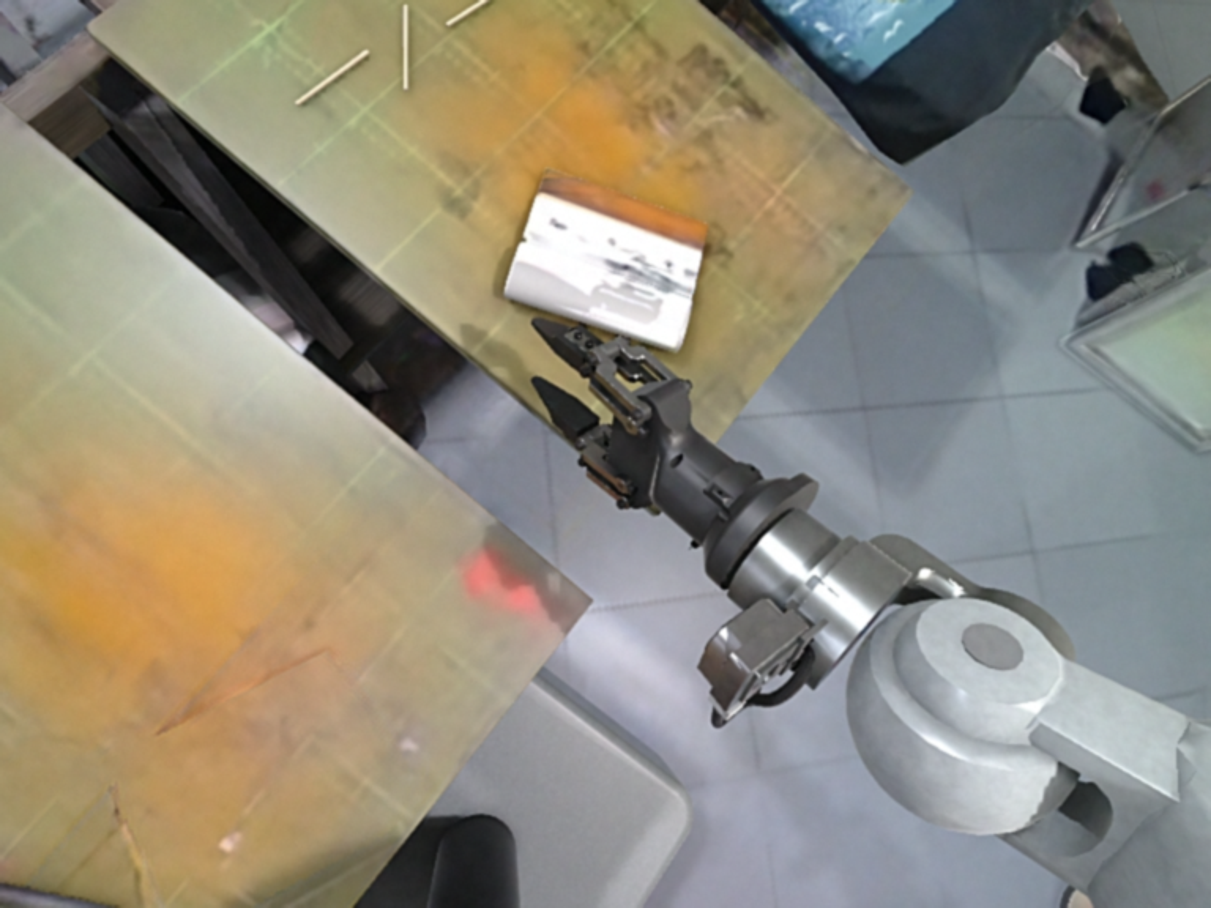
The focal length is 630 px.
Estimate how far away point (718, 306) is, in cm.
55.7
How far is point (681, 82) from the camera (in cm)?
58.8
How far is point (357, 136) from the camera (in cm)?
52.5
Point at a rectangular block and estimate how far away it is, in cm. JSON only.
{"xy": [579, 265], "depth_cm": 51.5}
